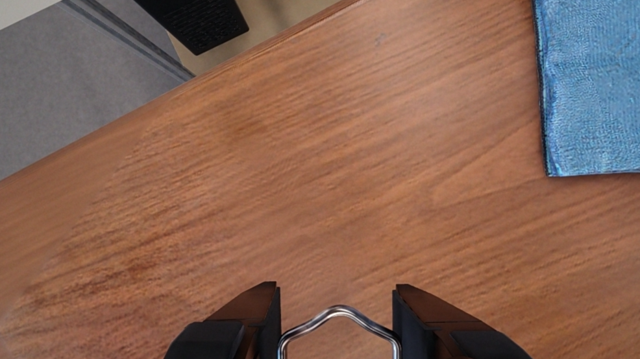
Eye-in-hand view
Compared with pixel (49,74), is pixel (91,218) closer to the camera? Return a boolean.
True

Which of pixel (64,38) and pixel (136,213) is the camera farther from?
pixel (64,38)

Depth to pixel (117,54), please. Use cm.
78.2

